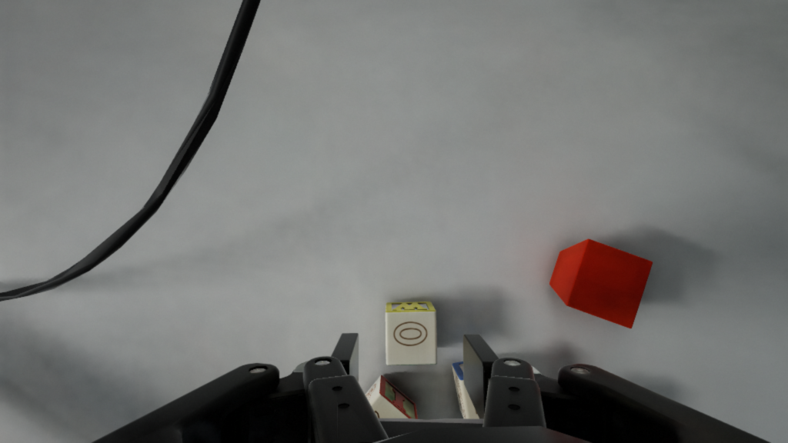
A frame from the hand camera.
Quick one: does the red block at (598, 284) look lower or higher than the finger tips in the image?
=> higher
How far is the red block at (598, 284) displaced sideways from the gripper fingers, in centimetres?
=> right by 11.0
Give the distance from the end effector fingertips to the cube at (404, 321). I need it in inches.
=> 2.1
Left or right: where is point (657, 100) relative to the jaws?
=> right
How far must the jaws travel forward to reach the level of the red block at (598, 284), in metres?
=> 0.052
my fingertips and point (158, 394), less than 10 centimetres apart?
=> no
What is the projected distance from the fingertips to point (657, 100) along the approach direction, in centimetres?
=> 8.6
